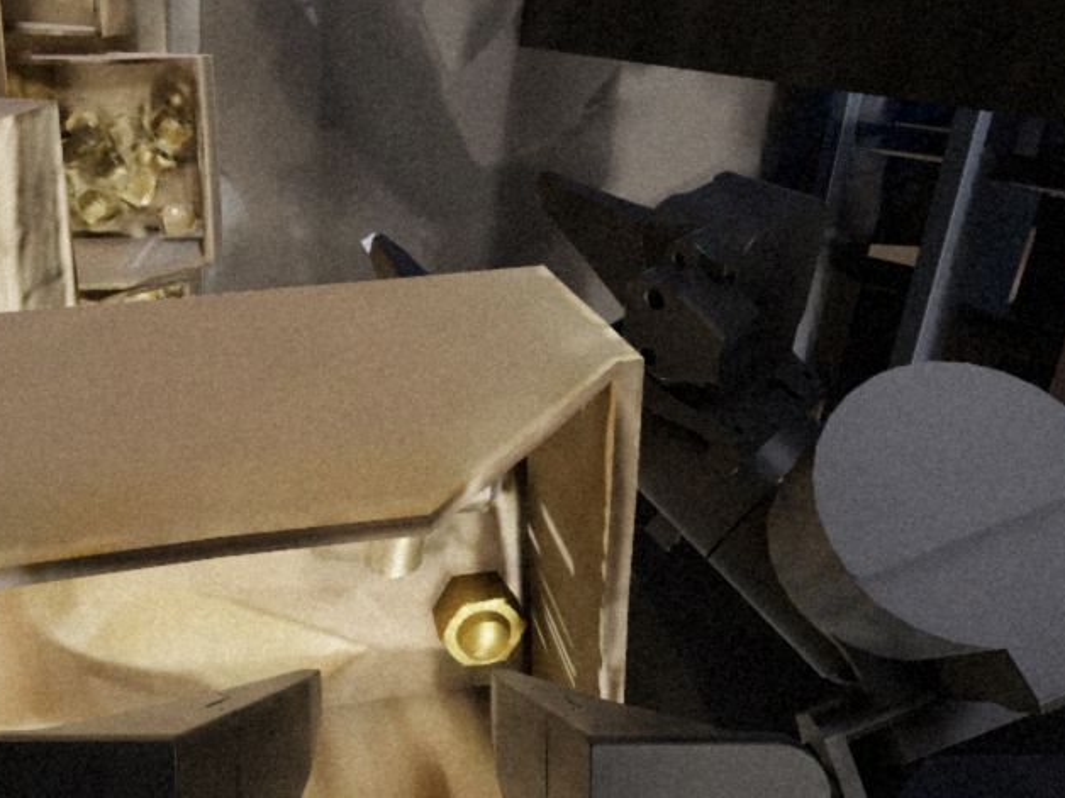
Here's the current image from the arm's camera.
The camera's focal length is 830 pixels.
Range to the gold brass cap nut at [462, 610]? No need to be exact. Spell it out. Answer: Twenty-two centimetres
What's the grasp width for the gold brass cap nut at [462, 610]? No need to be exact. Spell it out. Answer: Two centimetres
